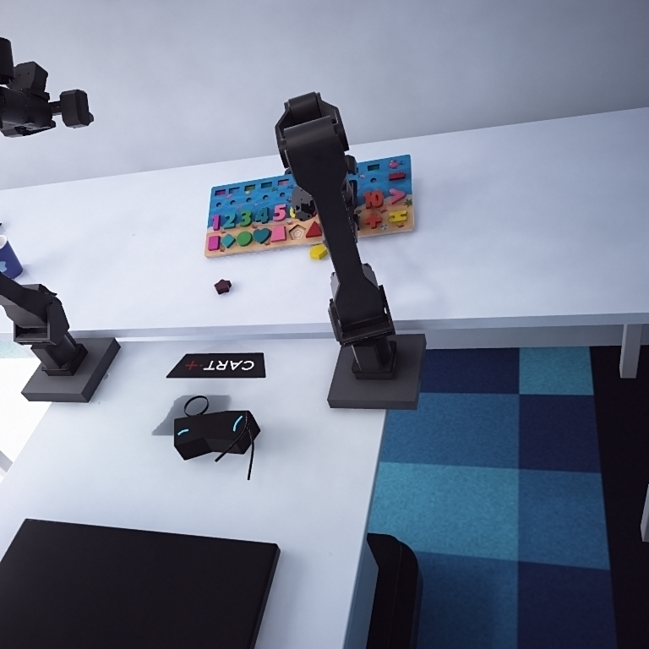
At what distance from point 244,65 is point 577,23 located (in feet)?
2.376

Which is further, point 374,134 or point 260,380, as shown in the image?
point 374,134

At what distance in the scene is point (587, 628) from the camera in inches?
52.97

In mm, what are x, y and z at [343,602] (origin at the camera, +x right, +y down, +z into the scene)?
(24, 346, 774)

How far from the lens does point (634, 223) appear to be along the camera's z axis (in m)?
1.061

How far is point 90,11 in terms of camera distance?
4.714ft

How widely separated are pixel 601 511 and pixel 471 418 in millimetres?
420

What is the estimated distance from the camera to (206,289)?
1236mm

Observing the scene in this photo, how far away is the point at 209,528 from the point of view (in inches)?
35.36

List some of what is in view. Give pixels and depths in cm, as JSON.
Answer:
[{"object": "puzzle board", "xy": [237, 202], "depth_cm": 133.5}]

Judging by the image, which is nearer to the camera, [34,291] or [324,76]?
[34,291]

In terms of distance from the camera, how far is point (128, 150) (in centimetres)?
170.0

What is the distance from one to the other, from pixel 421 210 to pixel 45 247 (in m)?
0.924

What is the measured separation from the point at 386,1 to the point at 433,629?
4.524 ft

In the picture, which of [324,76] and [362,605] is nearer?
[362,605]

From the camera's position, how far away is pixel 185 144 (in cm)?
164.7

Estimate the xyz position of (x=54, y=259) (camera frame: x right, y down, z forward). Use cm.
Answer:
(-63.9, -15.5, 147.5)

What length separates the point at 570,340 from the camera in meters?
1.874
